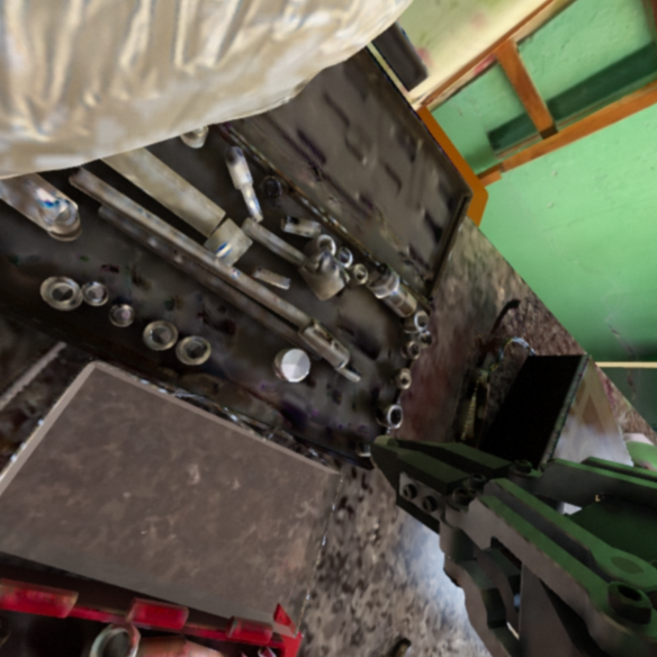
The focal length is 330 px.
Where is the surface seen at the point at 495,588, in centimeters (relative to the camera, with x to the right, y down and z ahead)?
(4.4, 6.9, 8.4)

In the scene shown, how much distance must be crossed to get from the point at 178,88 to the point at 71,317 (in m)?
0.103

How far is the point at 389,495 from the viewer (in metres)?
0.245

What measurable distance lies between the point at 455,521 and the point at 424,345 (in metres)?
0.154

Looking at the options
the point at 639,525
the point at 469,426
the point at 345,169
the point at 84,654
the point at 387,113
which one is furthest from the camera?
the point at 469,426

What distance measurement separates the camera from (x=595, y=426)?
12.22 inches

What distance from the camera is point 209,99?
11.0 cm

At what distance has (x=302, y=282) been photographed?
20.2 centimetres

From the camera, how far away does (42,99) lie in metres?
0.078

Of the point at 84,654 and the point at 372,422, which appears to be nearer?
the point at 84,654

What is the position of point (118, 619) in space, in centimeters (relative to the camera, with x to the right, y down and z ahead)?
(-8.6, 11.9, 12.9)

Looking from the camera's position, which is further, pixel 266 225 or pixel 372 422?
pixel 372 422

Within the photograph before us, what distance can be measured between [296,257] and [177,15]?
0.367 feet

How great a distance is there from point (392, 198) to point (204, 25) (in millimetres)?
190

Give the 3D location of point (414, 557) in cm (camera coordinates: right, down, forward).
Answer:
(6.9, 18.3, 25.4)

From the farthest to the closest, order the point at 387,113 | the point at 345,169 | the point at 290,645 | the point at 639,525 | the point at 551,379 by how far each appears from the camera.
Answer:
the point at 551,379
the point at 387,113
the point at 345,169
the point at 290,645
the point at 639,525

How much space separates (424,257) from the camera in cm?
27.5

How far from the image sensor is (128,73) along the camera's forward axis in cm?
8.4

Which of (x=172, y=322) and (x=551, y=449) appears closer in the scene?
(x=172, y=322)

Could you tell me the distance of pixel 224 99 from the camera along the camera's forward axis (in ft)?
0.375

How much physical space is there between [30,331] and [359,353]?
17.1 cm

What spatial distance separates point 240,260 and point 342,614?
240 millimetres

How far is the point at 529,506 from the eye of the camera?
82 millimetres
